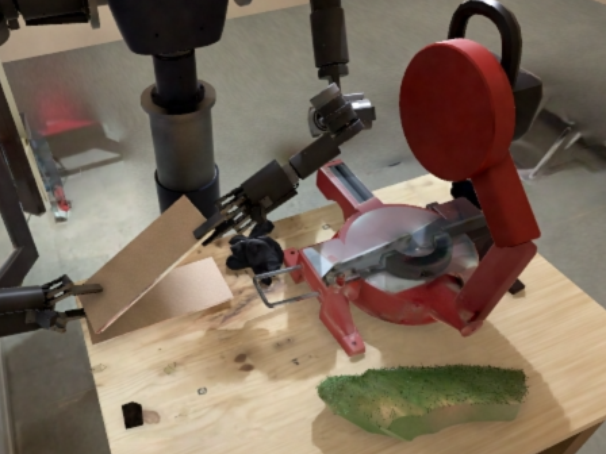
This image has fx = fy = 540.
Looking through the camera, the red mitre saw at column 490, row 91 is about 86.5 cm away.
The estimated depth of the point at column 345, row 383 from the camera is 91.7 cm.
Looking through the camera, the point at column 355, row 406 is about 91.0 cm away.
Weighing the point at column 162, row 66 against the point at column 432, row 415 for camera distance, the nearer is the point at column 432, row 415.
From where the picture was taken, the point at column 345, row 47 is about 130.0 cm away.
